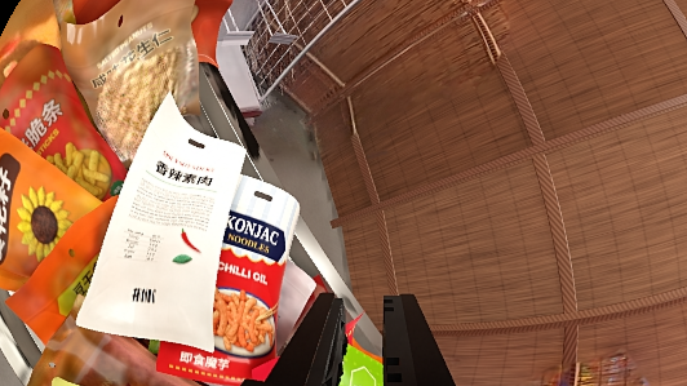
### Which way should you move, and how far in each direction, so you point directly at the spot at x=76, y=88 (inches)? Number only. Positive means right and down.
-11.4, -5.4

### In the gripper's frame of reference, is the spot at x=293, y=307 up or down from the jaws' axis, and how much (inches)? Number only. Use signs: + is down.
5.3

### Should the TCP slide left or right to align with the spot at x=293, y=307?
left

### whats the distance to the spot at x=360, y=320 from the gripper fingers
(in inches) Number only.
14.6

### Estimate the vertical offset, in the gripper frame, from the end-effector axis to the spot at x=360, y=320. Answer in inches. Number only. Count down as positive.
7.1

